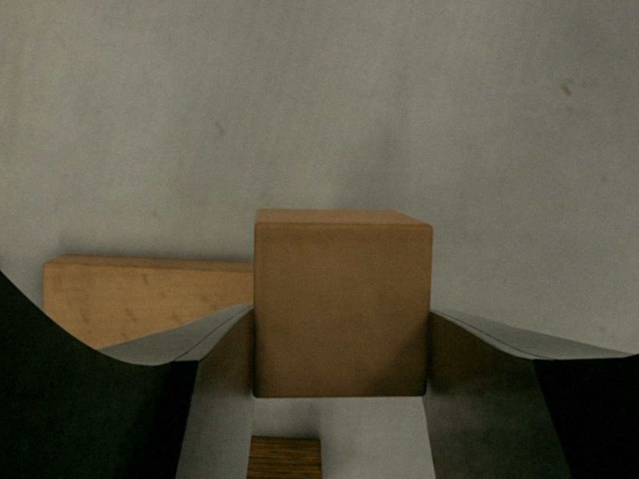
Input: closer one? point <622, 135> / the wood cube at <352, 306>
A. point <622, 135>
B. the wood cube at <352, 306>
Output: B. the wood cube at <352, 306>
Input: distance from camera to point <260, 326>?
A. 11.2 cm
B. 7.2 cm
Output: A. 11.2 cm
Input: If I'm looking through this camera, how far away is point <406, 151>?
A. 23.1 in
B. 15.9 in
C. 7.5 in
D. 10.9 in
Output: C. 7.5 in
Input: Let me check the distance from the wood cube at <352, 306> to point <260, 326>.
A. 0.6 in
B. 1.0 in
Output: A. 0.6 in
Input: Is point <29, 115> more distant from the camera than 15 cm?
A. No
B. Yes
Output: B. Yes
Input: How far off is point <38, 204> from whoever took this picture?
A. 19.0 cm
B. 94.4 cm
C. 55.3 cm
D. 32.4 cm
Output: A. 19.0 cm
